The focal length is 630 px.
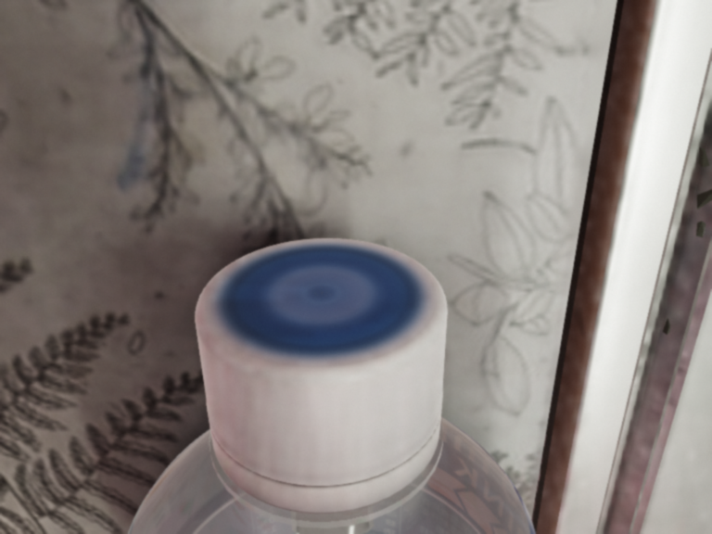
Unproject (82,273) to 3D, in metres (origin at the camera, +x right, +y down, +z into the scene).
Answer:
(-0.047, 0.001, 0.107)

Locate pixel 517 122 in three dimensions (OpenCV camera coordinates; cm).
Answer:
(2.5, -2.2, 9.8)

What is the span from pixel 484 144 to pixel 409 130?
0.48 inches

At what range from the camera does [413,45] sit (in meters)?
0.091

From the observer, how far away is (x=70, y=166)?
98mm

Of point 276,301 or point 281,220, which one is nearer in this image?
point 276,301

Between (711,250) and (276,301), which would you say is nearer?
(276,301)

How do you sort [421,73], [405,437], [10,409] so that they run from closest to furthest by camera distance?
[405,437] → [421,73] → [10,409]

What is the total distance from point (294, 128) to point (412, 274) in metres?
0.033

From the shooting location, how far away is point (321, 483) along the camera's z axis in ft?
0.226

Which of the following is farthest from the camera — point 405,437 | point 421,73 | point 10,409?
point 10,409

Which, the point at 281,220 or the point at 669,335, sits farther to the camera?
the point at 669,335

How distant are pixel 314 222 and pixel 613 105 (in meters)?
0.052

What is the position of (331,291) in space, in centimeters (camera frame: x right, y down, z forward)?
(-0.3, 0.3, 7.5)

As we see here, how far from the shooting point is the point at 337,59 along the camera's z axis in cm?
9.2

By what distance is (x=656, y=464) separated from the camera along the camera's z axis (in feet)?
0.445

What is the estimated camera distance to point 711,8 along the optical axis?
88 millimetres

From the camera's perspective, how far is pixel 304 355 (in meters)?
0.064

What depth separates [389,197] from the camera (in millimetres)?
103

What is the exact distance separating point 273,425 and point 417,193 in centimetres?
5.1

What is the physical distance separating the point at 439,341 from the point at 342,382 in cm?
1.3

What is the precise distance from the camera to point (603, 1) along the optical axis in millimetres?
90

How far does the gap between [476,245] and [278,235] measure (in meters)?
0.034
